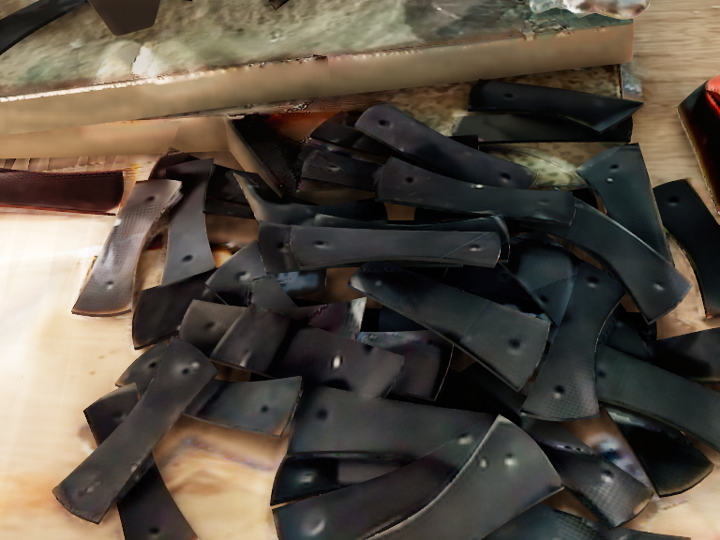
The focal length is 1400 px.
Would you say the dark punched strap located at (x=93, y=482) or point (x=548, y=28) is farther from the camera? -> point (x=548, y=28)
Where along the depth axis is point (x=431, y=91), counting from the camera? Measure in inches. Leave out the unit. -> 19.5
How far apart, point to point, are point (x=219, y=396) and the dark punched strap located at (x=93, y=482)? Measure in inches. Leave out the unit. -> 1.7
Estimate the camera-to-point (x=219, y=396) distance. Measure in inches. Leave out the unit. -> 16.3
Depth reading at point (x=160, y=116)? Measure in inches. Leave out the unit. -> 19.6
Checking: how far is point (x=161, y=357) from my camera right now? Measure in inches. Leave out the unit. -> 17.0
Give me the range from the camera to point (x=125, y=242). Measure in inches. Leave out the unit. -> 18.5
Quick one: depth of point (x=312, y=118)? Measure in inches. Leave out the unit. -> 19.3
